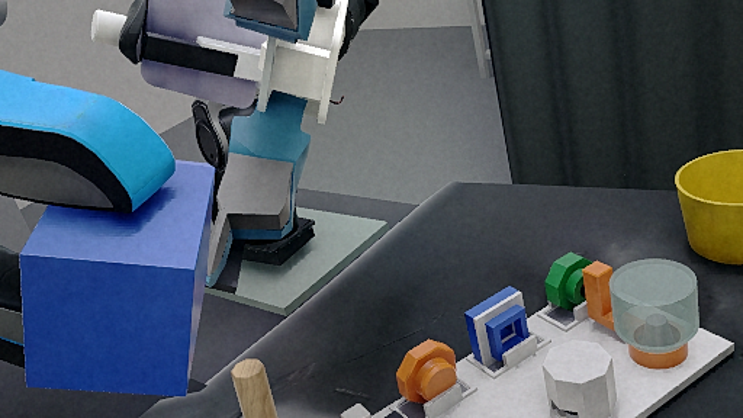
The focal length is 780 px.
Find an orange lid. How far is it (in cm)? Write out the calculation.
Position in the image: (430, 359)
Endpoints: (399, 388), (453, 354)
Apparent size = √((453 − 399)² + (388 − 354)²) = 64 px
Actual size ≈ 4.6 cm
Depth = focal length × actual size / apparent size = 780 × 4.6 / 64 = 56.1 cm
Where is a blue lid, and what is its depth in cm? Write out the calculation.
Position in the image: (491, 327)
Endpoints: (470, 343), (525, 311)
Apparent size = √((525 − 470)² + (343 − 311)²) = 64 px
Actual size ≈ 4.7 cm
Depth = focal length × actual size / apparent size = 780 × 4.7 / 64 = 57.3 cm
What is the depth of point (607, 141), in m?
1.621
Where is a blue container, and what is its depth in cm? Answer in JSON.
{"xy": [105, 302], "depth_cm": 20.8}
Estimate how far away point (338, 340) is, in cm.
66.9
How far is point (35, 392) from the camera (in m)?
0.711
